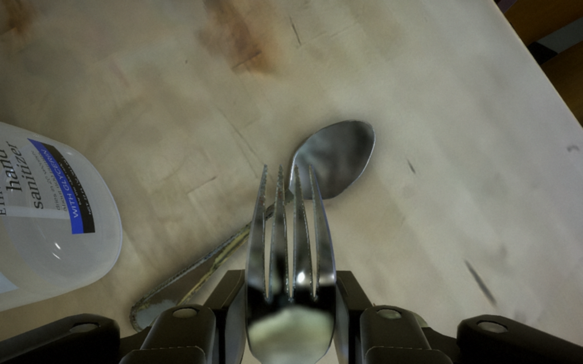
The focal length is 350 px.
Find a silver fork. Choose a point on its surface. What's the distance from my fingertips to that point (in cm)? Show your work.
Where the fingertips would meet: pixel (290, 297), depth ≈ 11.9 cm
Silver fork: pixel (280, 340), depth ≈ 10.5 cm
Ahead = object depth − fingertip depth = 10.5 − 11.9 = -1.4 cm
Right of the fingertips ≈ -0.3 cm
Down from the fingertips ≈ 0.8 cm
Distance = √(ahead² + right² + down²) = √((-1.4)² + (-0.3)² + 0.8²) = 1.6 cm
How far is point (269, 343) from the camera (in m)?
0.105
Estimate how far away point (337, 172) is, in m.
0.231
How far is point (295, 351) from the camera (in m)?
0.107
